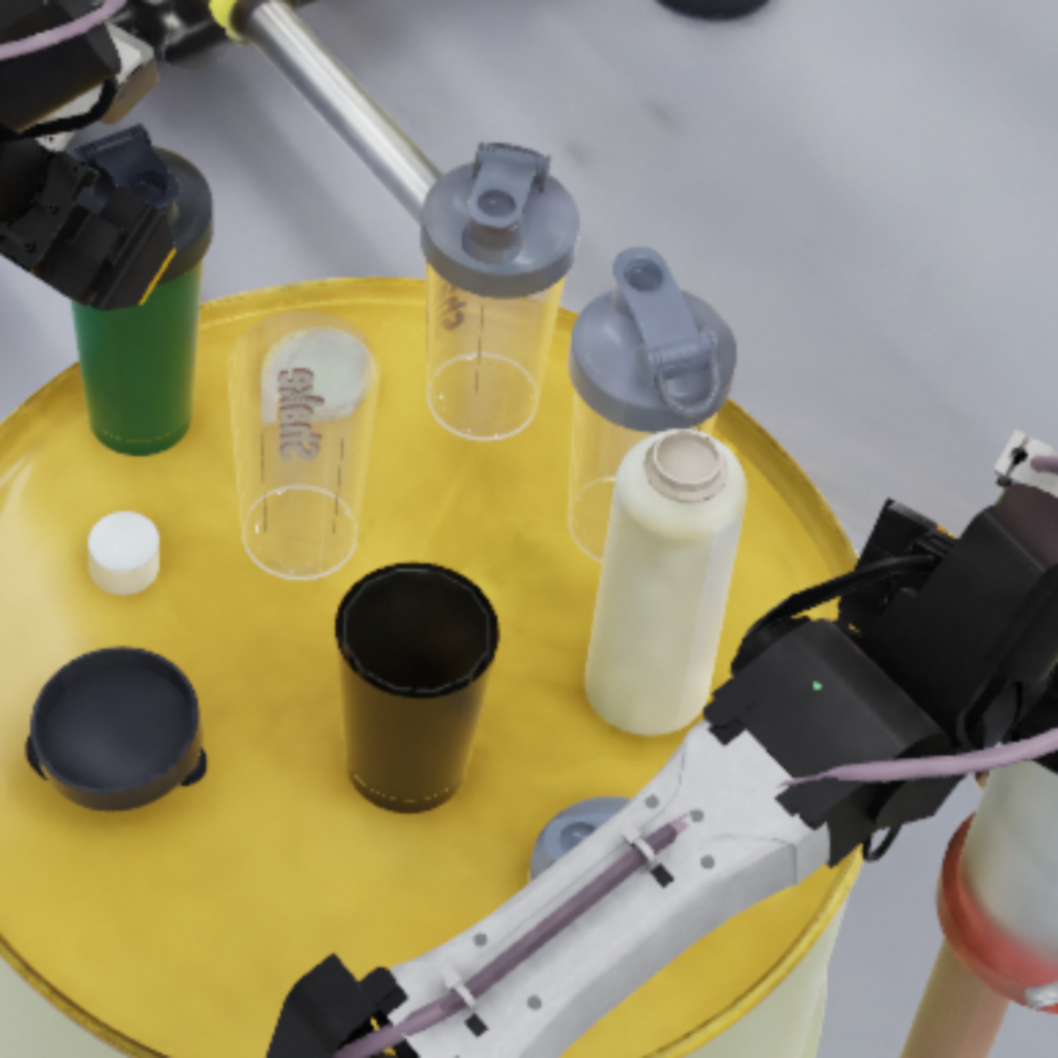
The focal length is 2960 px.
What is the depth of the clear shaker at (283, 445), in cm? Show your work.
True size ≈ 7.8 cm
Endpoints: (233, 445), (370, 445)
Apparent size = 370 − 233 = 137 px
Distance = focal length × true size ÷ apparent size = 2960 × 7.8 ÷ 137 = 168.5 cm
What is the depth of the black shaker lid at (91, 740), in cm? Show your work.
True size ≈ 10.0 cm
Endpoints: (33, 768), (194, 693)
Apparent size = √((194 − 33)² + (768 − 693)²) = 178 px
Distance = focal length × true size ÷ apparent size = 2960 × 10.0 ÷ 178 = 166.3 cm
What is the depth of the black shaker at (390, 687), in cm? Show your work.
True size ≈ 8.0 cm
Endpoints: (338, 687), (485, 687)
Apparent size = 485 − 338 = 147 px
Distance = focal length × true size ÷ apparent size = 2960 × 8.0 ÷ 147 = 161.1 cm
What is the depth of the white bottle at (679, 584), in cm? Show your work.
True size ≈ 6.9 cm
Endpoints: (602, 570), (727, 594)
Apparent size = √((727 − 602)² + (594 − 570)²) = 127 px
Distance = focal length × true size ÷ apparent size = 2960 × 6.9 ÷ 127 = 160.8 cm
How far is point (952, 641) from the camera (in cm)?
117.6
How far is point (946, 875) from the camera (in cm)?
172.6
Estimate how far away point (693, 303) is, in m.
1.678
